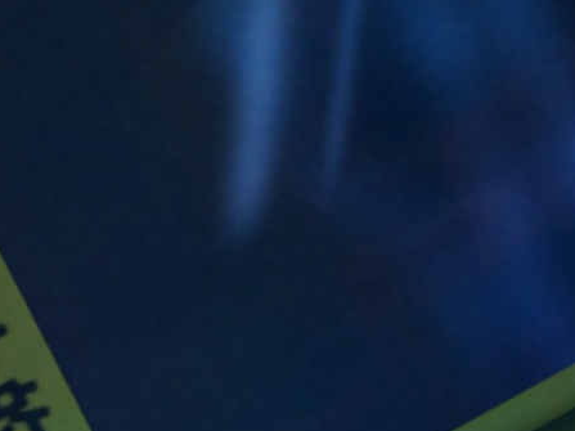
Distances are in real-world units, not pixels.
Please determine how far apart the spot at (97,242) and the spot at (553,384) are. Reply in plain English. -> About 99 mm.
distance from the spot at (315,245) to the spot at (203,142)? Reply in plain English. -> I get 32 mm.
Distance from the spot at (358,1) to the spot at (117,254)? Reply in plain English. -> The distance is about 54 mm.
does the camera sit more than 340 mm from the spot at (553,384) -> Yes
